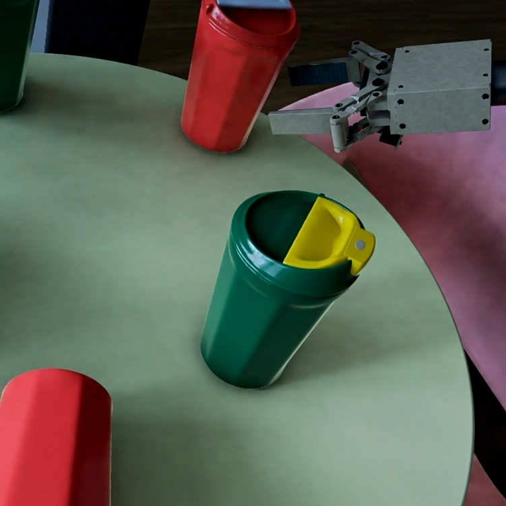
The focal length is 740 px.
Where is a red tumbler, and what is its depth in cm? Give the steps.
Position in the image: (228, 71)
Edge pixels: (189, 73), (265, 99)
Size in pixels = sqrt((265 - 189)^2 + (99 - 73)^2) = 80 px
Physical size ≈ 7.3 cm
Depth = focal length * physical size / size in pixels = 740 * 7.3 / 80 = 67.5 cm
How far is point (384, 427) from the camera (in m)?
0.55
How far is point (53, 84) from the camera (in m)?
0.70
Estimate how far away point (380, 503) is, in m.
0.51
